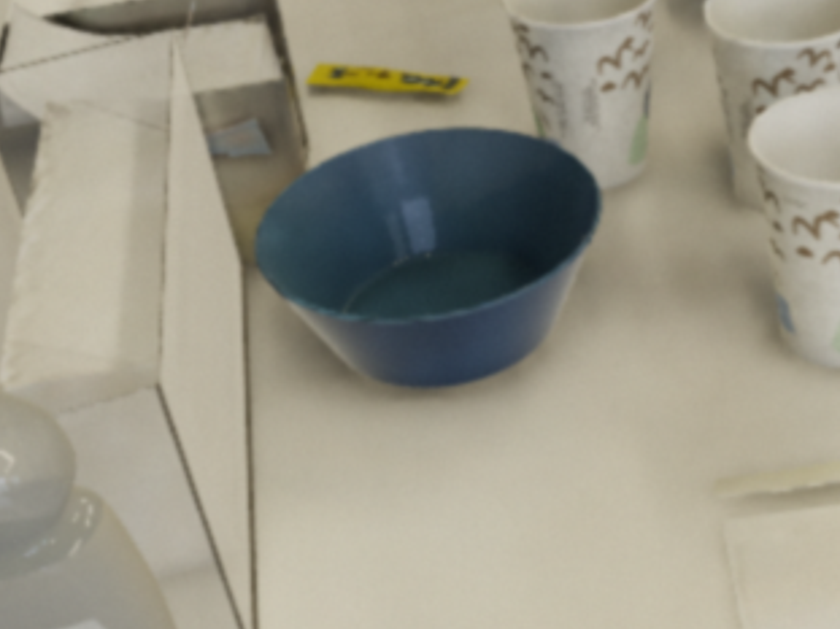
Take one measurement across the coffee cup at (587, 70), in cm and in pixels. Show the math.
Actual span ~ 7.3 cm
Endpoints: (521, 65), (650, 76)
Apparent span = sqrt((650 - 521)**2 + (76 - 65)**2) = 129 px
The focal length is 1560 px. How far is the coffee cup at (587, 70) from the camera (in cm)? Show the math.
Depth = focal length * actual span / apparent span = 1560 * 7.3 / 129 = 88.3 cm
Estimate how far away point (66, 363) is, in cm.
62.6
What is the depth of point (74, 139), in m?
0.77
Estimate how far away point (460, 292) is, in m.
0.84
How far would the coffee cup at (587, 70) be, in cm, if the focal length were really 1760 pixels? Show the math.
Depth = focal length * actual span / apparent span = 1760 * 7.3 / 129 = 99.6 cm
